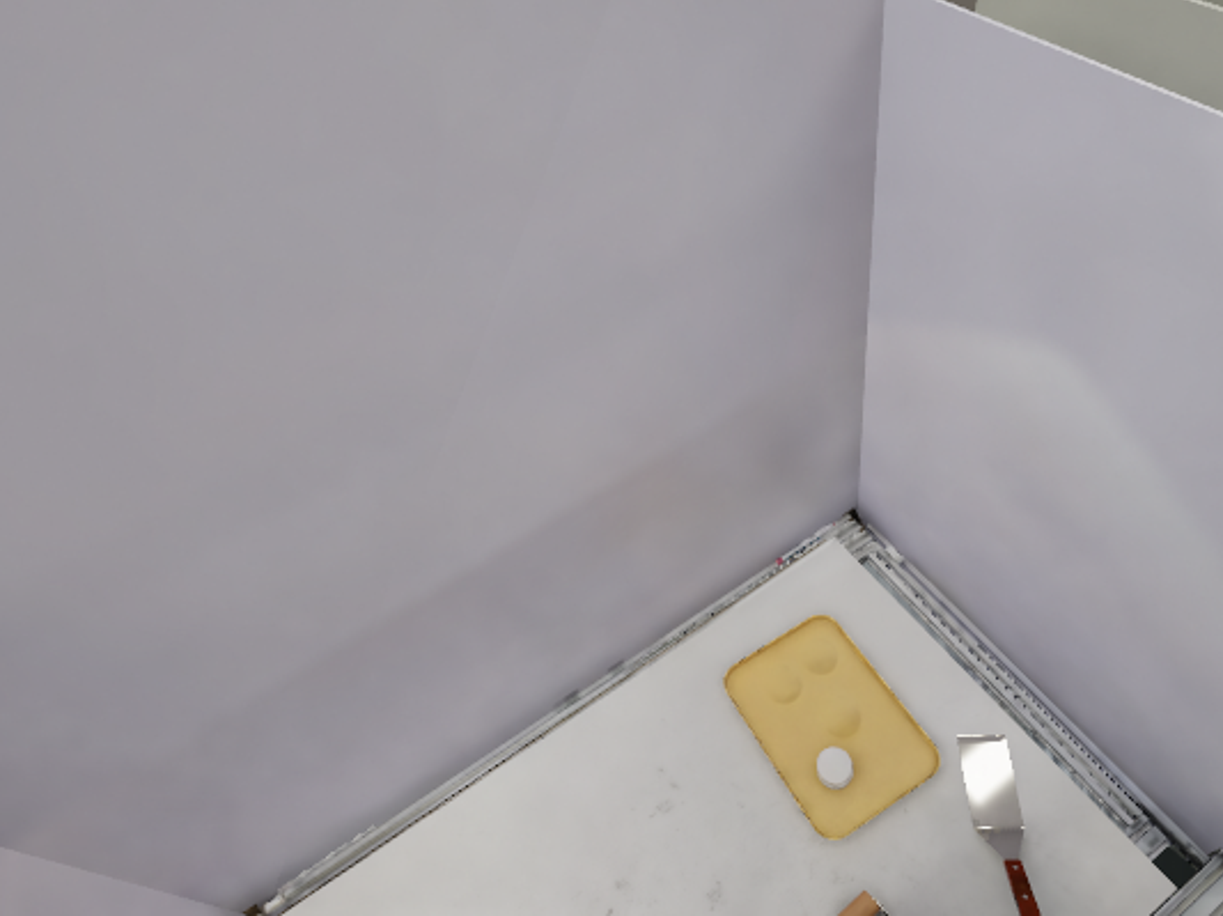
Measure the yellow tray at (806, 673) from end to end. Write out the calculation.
Physical size: about 31.3 cm
Opposite edges: (775, 638), (888, 807)
Apparent size = sqrt((888 - 775)^2 + (807 - 638)^2) = 203 px
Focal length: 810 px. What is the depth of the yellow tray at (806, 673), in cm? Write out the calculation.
Distance = focal length * physical size / apparent size = 810 * 31.3 / 203 = 124.9 cm
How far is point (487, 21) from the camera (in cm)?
62.1
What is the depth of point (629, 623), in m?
1.334
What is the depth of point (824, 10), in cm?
78.7
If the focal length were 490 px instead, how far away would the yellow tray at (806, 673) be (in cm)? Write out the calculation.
Distance = focal length * physical size / apparent size = 490 * 31.3 / 203 = 75.6 cm
